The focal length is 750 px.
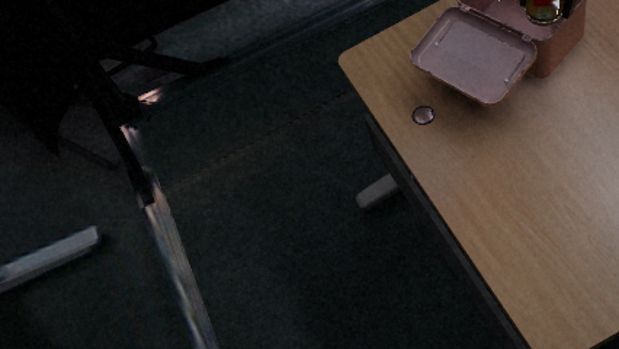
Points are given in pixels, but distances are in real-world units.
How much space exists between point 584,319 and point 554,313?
0.159 ft

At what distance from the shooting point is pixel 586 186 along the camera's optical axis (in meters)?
1.343

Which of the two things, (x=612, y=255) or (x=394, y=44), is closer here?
(x=612, y=255)

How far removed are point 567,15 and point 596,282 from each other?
1.564 ft

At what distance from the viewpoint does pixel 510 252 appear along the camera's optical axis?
1316mm

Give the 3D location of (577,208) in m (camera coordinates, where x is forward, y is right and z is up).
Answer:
(1.326, 0.479, -0.061)

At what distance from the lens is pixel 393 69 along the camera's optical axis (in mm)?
1589

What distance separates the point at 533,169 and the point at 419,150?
0.729 feet

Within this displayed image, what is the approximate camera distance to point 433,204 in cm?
140.3

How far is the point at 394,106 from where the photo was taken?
60.56 inches

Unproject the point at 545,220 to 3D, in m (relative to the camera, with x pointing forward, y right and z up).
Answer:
(1.330, 0.423, -0.082)

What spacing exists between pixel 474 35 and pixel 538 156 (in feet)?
0.874

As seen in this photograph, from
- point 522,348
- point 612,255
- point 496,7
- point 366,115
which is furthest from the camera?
point 366,115

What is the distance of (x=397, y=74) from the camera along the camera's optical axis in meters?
1.578

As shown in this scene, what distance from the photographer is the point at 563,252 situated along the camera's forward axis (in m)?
1.293

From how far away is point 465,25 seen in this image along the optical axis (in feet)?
4.812

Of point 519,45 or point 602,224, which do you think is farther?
point 519,45

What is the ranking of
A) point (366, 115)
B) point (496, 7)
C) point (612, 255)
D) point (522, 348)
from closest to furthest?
point (612, 255) → point (522, 348) → point (496, 7) → point (366, 115)

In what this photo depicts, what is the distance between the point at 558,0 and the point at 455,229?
0.456 metres

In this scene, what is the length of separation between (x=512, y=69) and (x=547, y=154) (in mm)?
174

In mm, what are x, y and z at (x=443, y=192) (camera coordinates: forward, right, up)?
(1409, 254, -34)

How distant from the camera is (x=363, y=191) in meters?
2.084

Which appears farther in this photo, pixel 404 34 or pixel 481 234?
pixel 404 34
